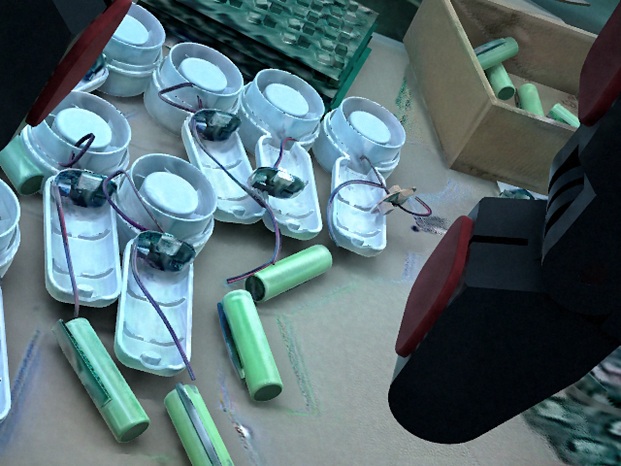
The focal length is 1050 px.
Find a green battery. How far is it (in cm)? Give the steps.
Pixel: (199, 432)
Edges: (179, 437), (212, 421)
Span in the image = sqrt((212 - 179)^2 + (437 - 421)^2) = 37 px
Physical span ≈ 1.4 cm
Depth = focal length * physical span / span in the image = 1050 * 1.4 / 37 = 39.7 cm
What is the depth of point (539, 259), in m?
0.23
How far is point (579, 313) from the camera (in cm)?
22.1
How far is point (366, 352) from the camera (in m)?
0.48
